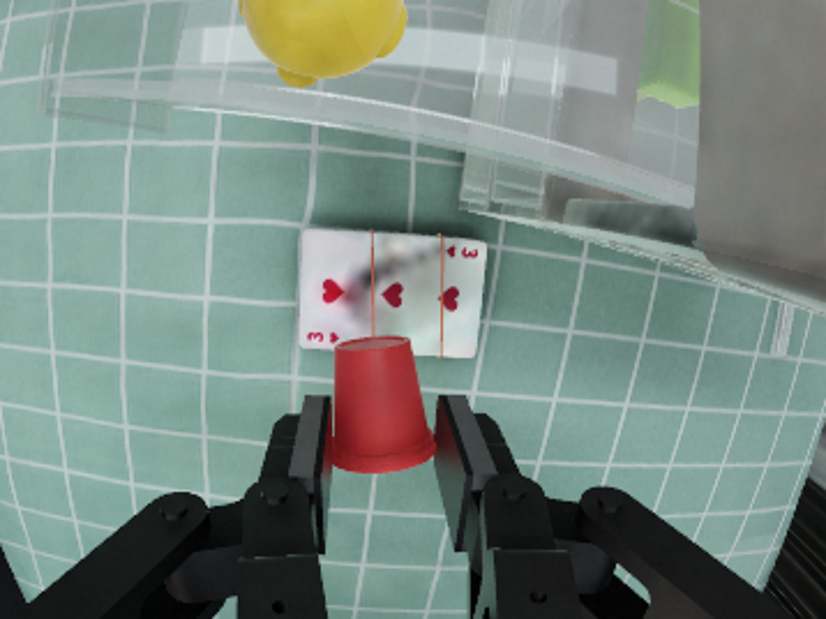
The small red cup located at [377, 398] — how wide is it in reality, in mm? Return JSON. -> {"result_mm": 23}
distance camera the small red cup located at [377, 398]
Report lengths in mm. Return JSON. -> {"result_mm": 126}
